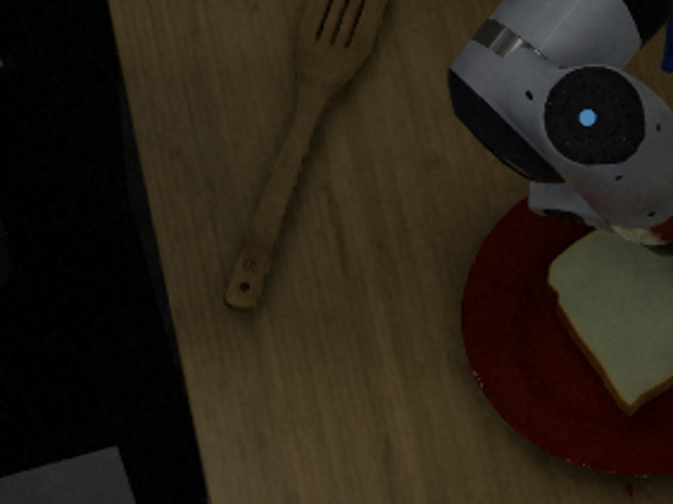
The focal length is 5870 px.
Q1. How far off is point (141,36) from whoever took this picture?
[a] 868cm
[b] 315cm
[c] 442cm
[d] 619cm
A1. [c] 442cm

Q2. What depth does the camera see the wooden spatula seen at (317,86) at?
[a] 438cm
[b] 213cm
A2. [a] 438cm

Q3. From where this photo was taken, how far away is point (134,212)?
[a] 296cm
[b] 527cm
A3. [b] 527cm

Q4. Say whether point (262,55) is located less than 280cm from the camera that shot this.
[a] No
[b] Yes
A4. [a] No

Q5. Not the pixel distance, the real one: how far is point (141,36) from point (134,212)?
[a] 178cm
[b] 368cm
[c] 42cm
[d] 86cm
A5. [d] 86cm

